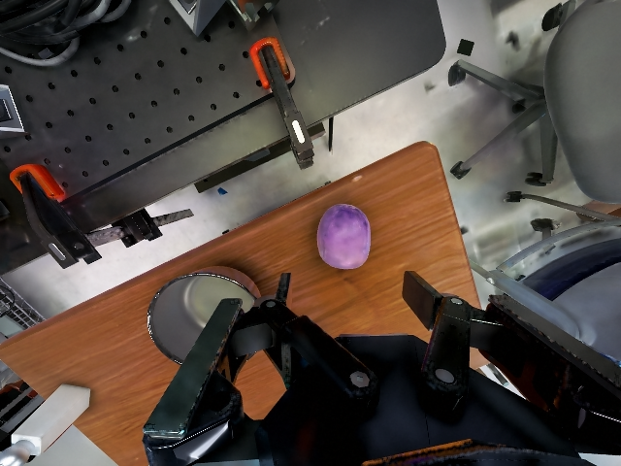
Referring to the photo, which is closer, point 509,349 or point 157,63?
point 509,349

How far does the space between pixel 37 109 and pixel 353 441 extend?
35.6 cm

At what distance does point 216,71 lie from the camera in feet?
0.68

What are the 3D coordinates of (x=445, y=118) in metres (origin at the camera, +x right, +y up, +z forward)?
(0.596, 0.502, 0.949)

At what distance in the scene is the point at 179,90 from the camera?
0.691 ft

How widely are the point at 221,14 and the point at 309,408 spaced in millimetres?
294

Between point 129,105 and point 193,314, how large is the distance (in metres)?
0.24

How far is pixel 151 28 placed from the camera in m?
0.20

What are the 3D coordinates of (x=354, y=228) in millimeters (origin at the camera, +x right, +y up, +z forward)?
(41, 4, 199)

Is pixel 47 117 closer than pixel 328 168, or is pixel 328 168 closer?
pixel 47 117

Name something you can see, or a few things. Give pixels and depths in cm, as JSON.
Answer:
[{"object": "white shaker", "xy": [73, 404], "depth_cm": 27.2}, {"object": "coiled grey cable", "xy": [96, 17], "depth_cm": 17.5}, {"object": "clamp", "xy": [42, 198], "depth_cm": 21.5}]

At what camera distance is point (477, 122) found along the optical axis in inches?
37.87

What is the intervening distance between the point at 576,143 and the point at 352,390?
2.694 ft

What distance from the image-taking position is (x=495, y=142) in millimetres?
867

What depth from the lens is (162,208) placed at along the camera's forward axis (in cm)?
97.4

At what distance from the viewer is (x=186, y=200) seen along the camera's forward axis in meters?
0.97

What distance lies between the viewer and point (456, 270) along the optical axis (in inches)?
11.08

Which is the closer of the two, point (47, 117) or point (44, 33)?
point (44, 33)
